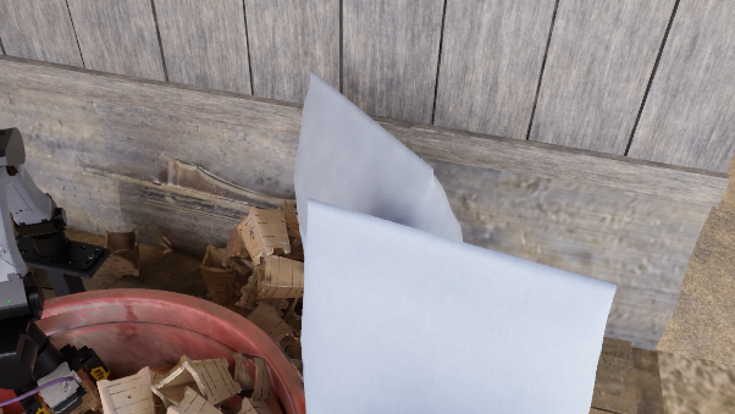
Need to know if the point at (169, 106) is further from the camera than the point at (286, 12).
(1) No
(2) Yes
(2)

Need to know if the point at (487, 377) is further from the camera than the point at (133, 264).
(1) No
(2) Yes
(1)

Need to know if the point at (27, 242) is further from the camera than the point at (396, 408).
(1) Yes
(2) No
(1)

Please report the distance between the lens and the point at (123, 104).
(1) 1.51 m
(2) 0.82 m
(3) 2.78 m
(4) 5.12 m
(1)

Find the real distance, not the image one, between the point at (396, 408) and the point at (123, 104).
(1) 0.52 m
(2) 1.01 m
(2)

